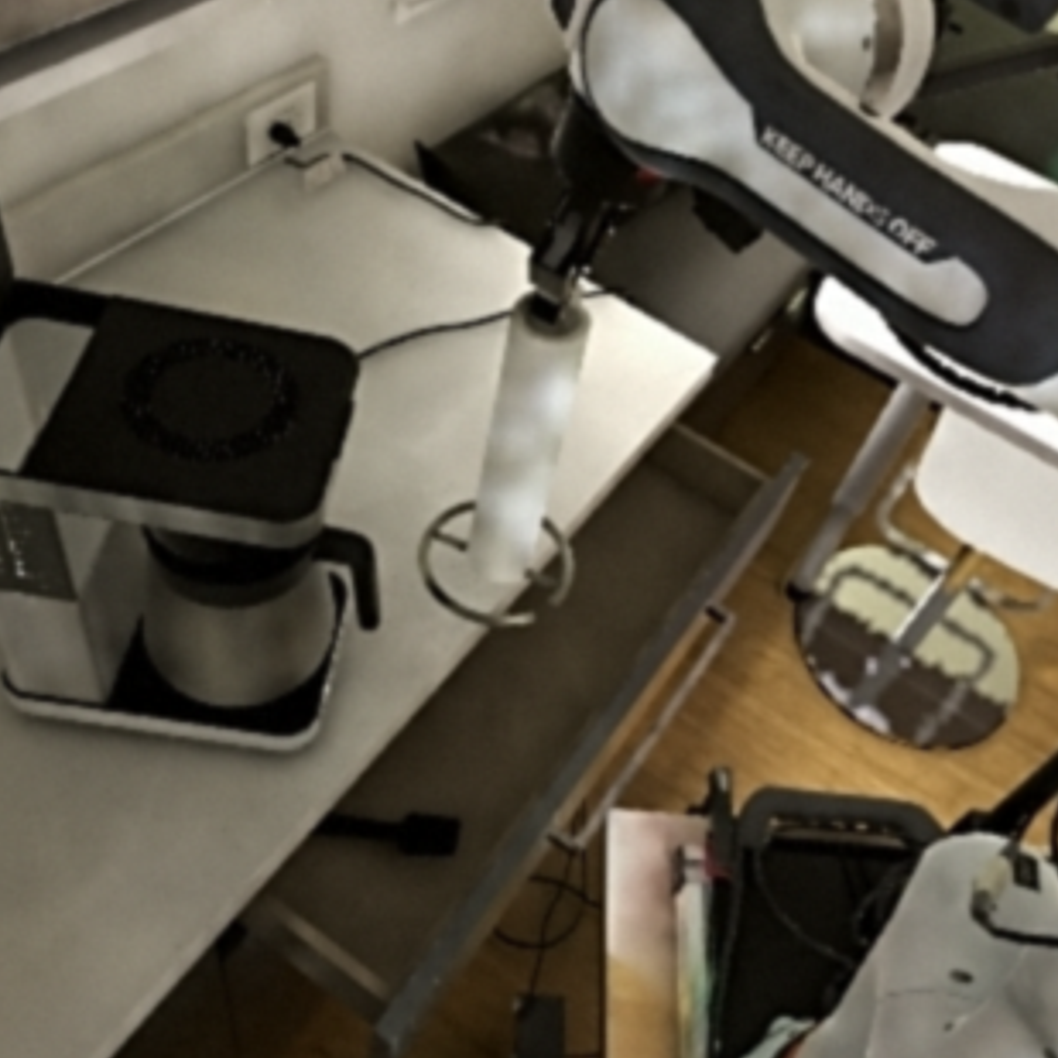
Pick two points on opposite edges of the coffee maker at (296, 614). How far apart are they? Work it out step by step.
Real span: about 18.2 cm
Edges: (144, 614), (379, 614)
Span in the image = 379 - 144 = 235 px
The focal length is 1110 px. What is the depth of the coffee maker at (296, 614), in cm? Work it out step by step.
Distance = focal length * real span / span in the image = 1110 * 18.2 / 235 = 86.0 cm
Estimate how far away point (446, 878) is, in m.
1.08
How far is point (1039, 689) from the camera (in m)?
2.34
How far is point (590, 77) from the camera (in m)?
0.49
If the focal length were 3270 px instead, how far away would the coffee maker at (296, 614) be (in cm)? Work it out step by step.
Distance = focal length * real span / span in the image = 3270 * 18.2 / 235 = 253.3 cm
